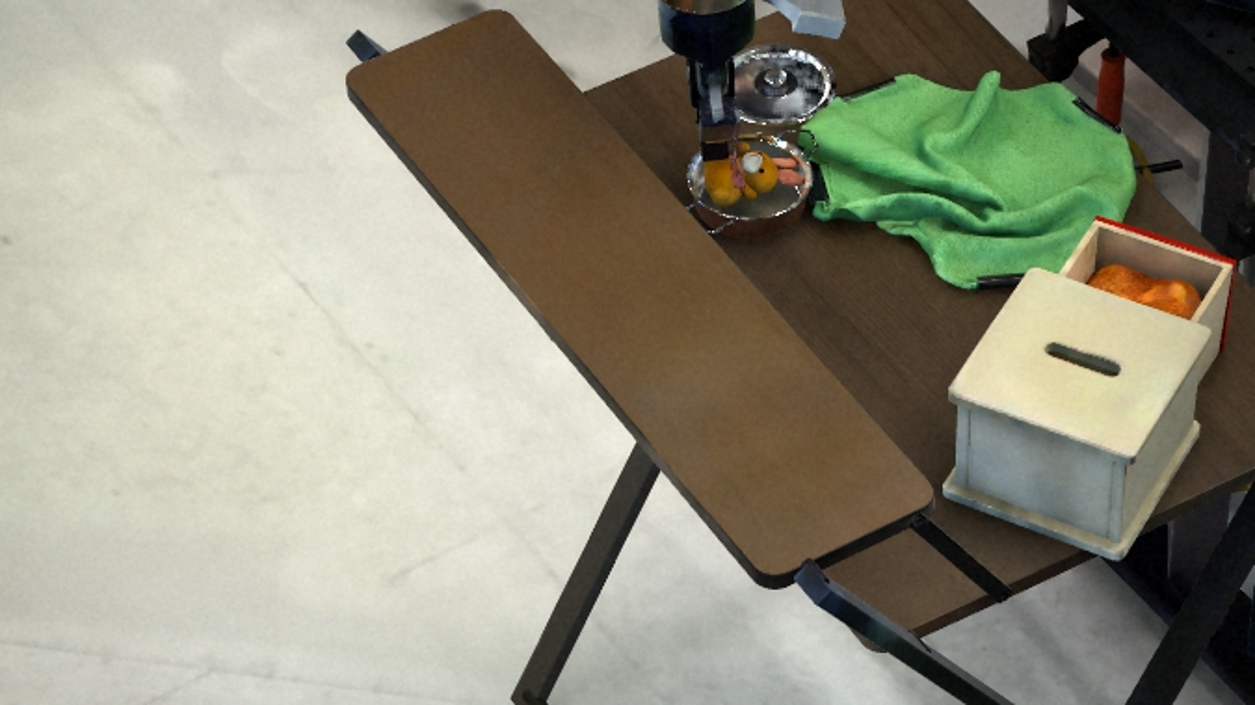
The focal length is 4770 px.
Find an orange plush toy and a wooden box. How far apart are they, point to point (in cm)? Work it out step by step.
Orange plush toy: pixel (757, 166), depth ≈ 375.4 cm
Wooden box: pixel (1114, 385), depth ≈ 348.5 cm
Difference across the image ≈ 30.3 cm
Depth difference = 375.4 - 348.5 = 26.9 cm
Straight-line distance = √(difference across the image² + depth difference²) = √(30.3² + 26.9²) = 40.5 cm
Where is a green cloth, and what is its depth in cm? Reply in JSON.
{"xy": [1008, 162], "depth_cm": 381.3}
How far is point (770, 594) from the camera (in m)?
4.449
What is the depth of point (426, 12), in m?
5.017
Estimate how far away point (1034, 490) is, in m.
3.523
